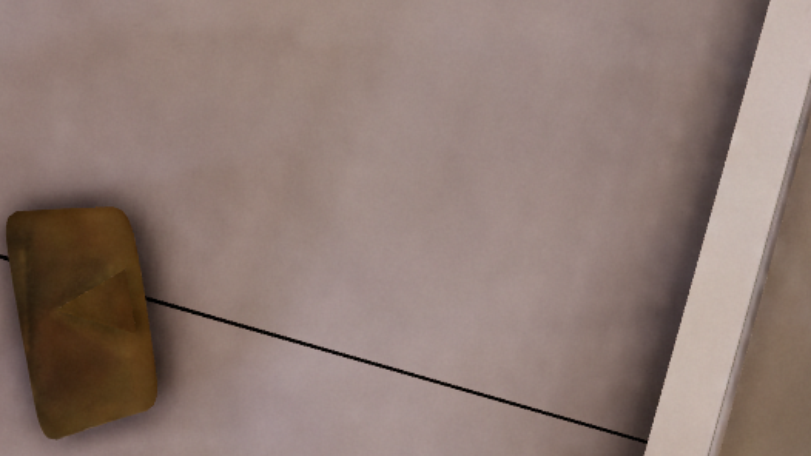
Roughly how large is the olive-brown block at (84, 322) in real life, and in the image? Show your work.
True size ~ 6.4 cm
Endpoints: (65, 208), (101, 424)
Size in pixels = sqrt((101 - 65)**2 + (424 - 208)**2) = 219 px
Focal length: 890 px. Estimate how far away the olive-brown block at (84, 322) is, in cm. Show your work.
Depth = focal length * true size / size in pixels = 890 * 6.4 / 219 = 26.0 cm
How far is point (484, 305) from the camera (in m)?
0.304
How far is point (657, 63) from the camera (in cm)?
32.2
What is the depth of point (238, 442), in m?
0.281
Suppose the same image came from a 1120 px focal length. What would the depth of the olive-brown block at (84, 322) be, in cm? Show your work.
Depth = focal length * true size / size in pixels = 1120 * 6.4 / 219 = 32.7 cm
